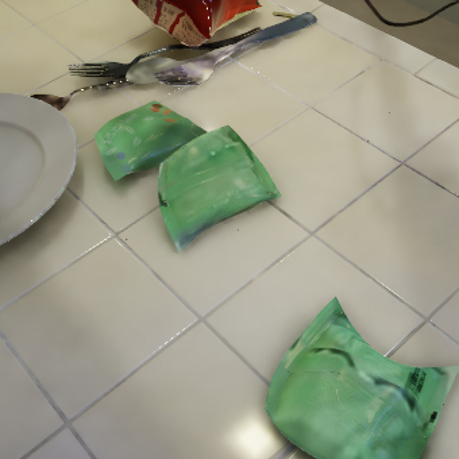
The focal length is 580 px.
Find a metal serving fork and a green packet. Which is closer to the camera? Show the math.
Metal serving fork: at (201, 74), depth ≈ 59.2 cm
Green packet: at (330, 411), depth ≈ 34.6 cm
Comparison: 34.6 < 59.2
Closer to the camera: green packet
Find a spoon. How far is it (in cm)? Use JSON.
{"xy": [151, 66], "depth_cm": 59.9}
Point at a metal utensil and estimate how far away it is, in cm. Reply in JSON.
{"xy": [53, 100], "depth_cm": 57.9}
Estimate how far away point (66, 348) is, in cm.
41.0
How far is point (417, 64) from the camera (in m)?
0.59
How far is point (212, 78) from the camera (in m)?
0.59
